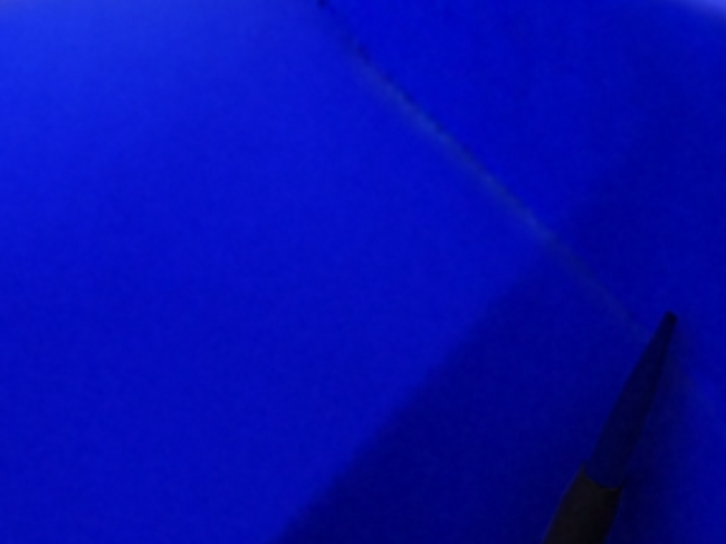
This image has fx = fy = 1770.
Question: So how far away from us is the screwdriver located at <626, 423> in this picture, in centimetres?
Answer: Approximately 12.2 centimetres.

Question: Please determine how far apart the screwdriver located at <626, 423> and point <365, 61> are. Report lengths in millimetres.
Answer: Estimated: 31 millimetres.

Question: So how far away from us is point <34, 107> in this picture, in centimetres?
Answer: The depth is 11.1 centimetres.

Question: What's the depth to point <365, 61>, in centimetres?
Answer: Its depth is about 11.8 centimetres.

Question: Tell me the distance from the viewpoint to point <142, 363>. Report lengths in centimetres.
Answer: Approximately 12.7 centimetres.

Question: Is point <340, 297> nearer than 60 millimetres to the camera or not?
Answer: No

